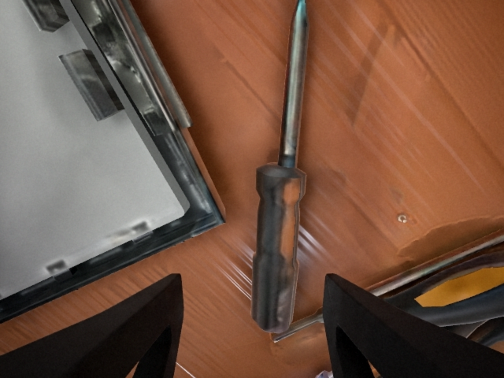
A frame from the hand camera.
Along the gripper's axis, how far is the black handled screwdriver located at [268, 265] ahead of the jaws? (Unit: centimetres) roughly 3.6 centimetres
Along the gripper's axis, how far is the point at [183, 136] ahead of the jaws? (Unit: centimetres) roughly 3.4 centimetres
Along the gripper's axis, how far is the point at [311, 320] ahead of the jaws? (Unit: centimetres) roughly 5.0 centimetres
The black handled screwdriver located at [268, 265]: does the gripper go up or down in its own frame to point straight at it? down
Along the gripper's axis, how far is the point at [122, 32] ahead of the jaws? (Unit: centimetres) roughly 3.9 centimetres
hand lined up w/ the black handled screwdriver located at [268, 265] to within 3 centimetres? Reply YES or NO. YES
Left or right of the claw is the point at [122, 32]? left
